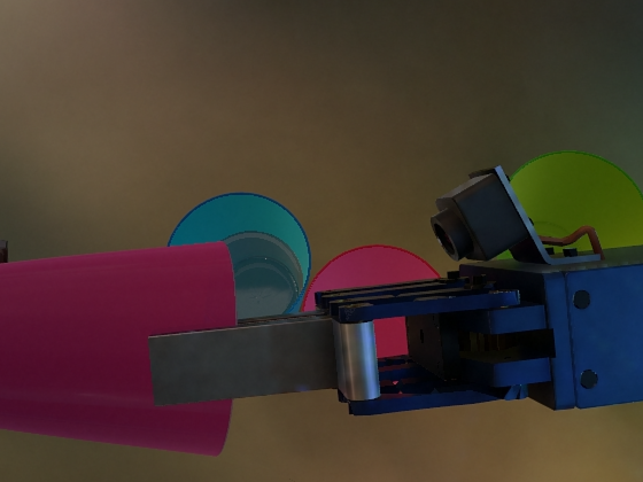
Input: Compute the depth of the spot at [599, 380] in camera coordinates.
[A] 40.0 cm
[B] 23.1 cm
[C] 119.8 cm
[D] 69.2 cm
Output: [B] 23.1 cm
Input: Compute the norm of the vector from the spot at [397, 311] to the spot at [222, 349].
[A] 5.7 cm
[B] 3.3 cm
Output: [A] 5.7 cm
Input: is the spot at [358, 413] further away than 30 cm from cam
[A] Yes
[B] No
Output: [B] No
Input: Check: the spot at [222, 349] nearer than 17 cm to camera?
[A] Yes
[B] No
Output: [B] No
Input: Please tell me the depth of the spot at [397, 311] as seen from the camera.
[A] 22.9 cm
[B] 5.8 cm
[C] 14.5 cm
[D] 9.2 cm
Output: [A] 22.9 cm
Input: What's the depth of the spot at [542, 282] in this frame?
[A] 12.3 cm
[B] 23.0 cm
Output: [B] 23.0 cm
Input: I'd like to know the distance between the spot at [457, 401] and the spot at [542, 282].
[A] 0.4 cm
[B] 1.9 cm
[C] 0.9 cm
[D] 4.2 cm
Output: [D] 4.2 cm
